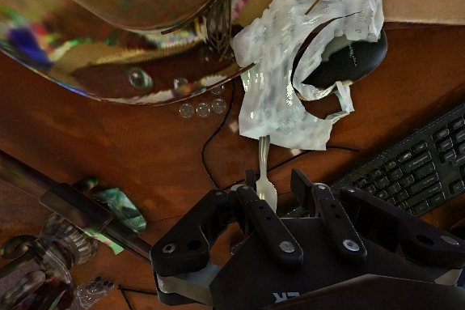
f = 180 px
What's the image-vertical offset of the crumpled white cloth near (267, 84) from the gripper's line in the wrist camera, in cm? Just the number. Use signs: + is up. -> +8.8
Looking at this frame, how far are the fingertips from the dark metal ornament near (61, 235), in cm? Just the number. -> 28.2
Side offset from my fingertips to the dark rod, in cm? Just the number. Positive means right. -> -21.6
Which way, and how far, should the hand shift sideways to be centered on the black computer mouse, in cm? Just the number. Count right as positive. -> +7.1
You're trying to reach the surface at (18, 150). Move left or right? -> left
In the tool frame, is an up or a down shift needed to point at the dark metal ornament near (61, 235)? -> down
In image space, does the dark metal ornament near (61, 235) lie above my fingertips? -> no
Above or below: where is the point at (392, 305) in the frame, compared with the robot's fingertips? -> below
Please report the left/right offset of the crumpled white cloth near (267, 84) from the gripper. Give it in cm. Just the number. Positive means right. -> -0.2
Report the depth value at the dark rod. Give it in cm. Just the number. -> 18.1
